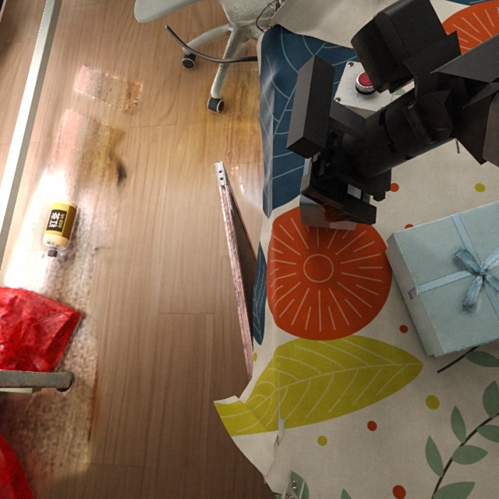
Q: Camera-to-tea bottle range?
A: 1.45 m.
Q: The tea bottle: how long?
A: 0.22 m.
